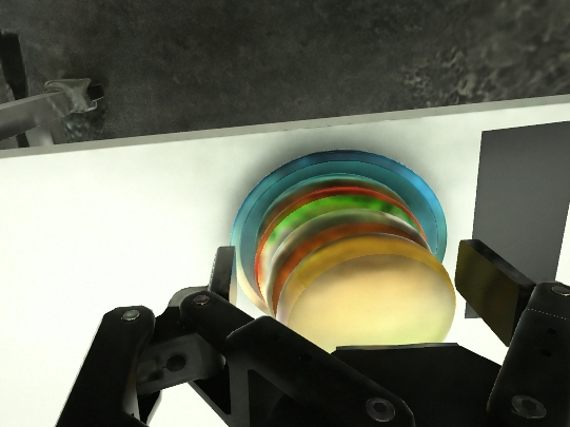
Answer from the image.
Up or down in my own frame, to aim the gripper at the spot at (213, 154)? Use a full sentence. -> In gripper coordinates, the vertical direction toward the spot at (213, 154) is up.
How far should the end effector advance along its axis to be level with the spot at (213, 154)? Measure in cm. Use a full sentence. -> The along-axis distance from the fingertips to the spot at (213, 154) works out to 2.7 cm.
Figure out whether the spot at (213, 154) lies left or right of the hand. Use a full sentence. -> To reach the spot at (213, 154), the hand has to go left.
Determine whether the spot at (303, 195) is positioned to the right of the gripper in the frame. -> No
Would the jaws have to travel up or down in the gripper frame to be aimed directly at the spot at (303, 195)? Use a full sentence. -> For pointing at the spot at (303, 195), the required vertical shift in the tool frame is up.
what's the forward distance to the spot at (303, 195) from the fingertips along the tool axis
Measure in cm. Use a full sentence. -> The along-axis distance from the fingertips to the spot at (303, 195) works out to 0.6 cm.
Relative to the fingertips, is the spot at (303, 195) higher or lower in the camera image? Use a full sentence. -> In the camera image, the spot at (303, 195) appears higher than the fingertips.
